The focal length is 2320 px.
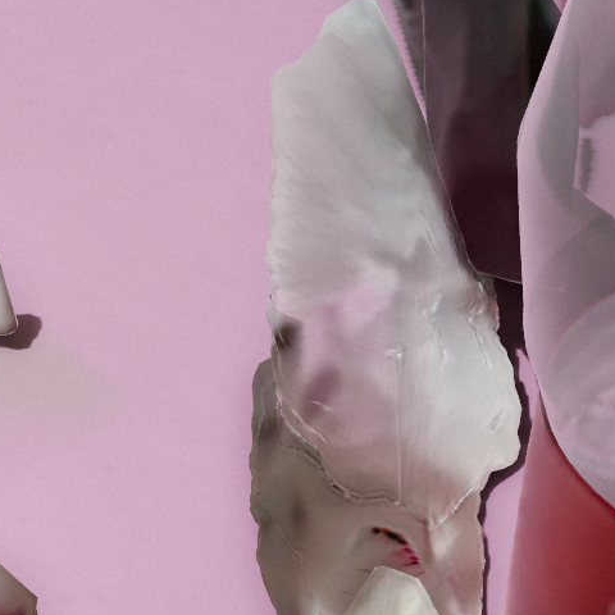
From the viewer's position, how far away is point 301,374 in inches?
20.53

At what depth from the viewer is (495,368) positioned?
558 millimetres

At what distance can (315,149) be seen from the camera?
1.853 ft

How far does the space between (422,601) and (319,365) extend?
8.5 centimetres

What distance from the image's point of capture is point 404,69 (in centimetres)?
59.9

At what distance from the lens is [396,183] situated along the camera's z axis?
1.877ft

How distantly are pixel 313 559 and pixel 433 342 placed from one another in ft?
0.215

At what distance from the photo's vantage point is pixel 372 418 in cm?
52.7

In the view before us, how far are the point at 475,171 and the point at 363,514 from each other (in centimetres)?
8.1

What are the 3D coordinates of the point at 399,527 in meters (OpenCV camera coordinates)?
(0.020, 0.049, 0.516)

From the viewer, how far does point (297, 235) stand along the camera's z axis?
543 mm

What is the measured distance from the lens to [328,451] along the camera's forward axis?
523mm

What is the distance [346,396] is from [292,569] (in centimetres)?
4.2

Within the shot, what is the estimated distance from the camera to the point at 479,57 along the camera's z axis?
1.697ft

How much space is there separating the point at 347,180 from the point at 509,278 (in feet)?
0.185

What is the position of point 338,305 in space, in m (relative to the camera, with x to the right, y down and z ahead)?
(0.007, 0.000, 0.538)

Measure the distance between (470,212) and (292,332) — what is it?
0.160 feet

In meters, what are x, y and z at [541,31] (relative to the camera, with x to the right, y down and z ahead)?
(0.053, -0.063, 0.527)
